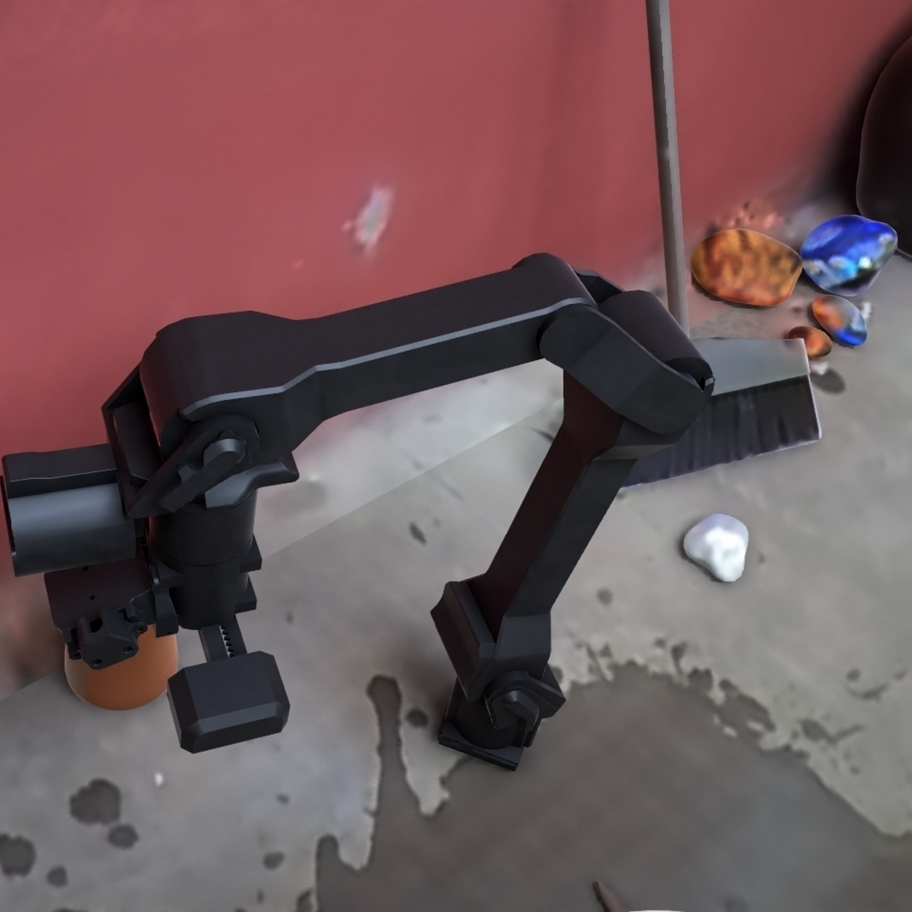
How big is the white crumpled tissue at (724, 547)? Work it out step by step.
Physical span: about 5.3 cm
Edge pixels: (695, 525), (744, 561)
Span in pixels = sqrt((744 - 695)^2 + (561 - 525)^2) = 61 px
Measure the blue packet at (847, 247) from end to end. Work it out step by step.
Physical span: about 9.2 cm
Edge pixels: (820, 287), (868, 218)
Span in pixels = sqrt((868 - 820)^2 + (287 - 218)^2) = 84 px
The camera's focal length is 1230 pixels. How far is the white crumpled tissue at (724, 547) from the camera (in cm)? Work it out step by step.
Depth = focal length * physical span / span in pixels = 1230 * 5.3 / 61 = 106.9 cm
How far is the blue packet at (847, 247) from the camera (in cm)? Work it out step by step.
Depth = focal length * physical span / span in pixels = 1230 * 9.2 / 84 = 134.7 cm
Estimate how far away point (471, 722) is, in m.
0.91
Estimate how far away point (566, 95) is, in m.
1.10
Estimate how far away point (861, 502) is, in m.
1.19
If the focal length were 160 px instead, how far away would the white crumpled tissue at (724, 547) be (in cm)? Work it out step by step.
Depth = focal length * physical span / span in pixels = 160 * 5.3 / 61 = 13.9 cm
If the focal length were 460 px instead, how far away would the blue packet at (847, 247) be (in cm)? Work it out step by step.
Depth = focal length * physical span / span in pixels = 460 * 9.2 / 84 = 50.4 cm
